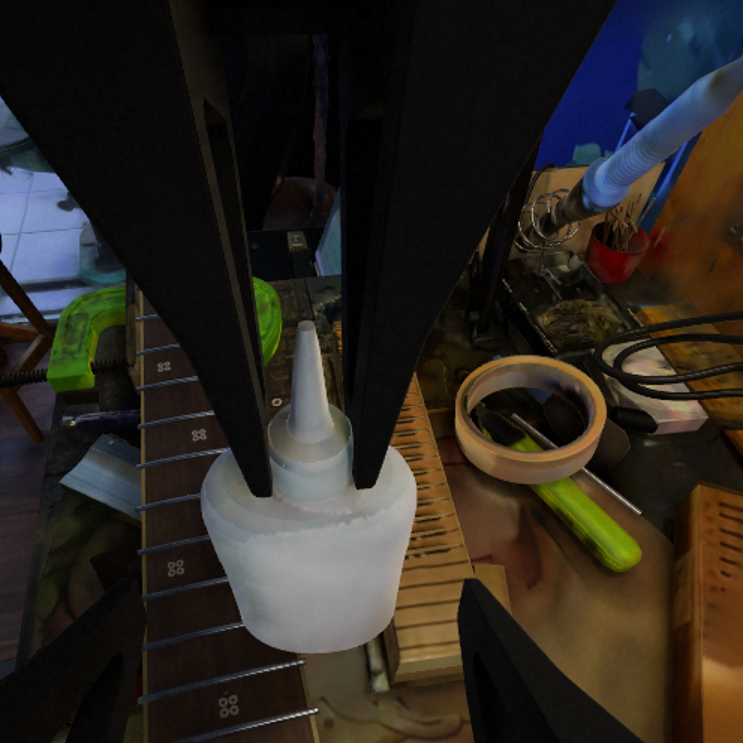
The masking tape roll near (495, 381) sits 395mm from the camera.
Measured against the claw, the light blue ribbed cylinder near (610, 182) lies right.
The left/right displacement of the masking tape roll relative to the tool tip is 123mm to the right.
